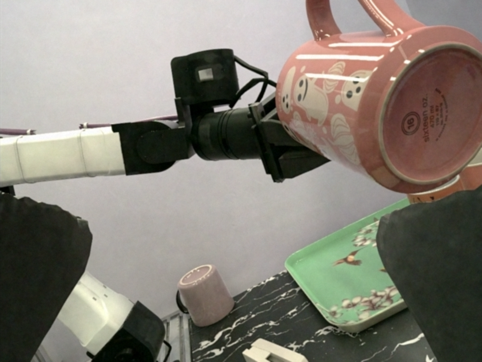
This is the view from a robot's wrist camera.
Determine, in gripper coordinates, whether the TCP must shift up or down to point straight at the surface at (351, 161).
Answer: down
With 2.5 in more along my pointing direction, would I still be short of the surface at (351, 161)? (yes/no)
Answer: yes
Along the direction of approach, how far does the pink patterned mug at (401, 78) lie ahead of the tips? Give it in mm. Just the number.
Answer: 88
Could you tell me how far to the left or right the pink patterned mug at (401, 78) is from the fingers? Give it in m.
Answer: right: 0.076
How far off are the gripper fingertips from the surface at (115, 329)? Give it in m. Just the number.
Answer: 0.410
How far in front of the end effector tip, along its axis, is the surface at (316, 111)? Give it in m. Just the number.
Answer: 0.123
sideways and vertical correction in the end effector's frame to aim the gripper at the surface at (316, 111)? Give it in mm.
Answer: right: 45 and down: 16
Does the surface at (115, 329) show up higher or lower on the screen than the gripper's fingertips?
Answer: lower
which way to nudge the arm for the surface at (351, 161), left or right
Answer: right
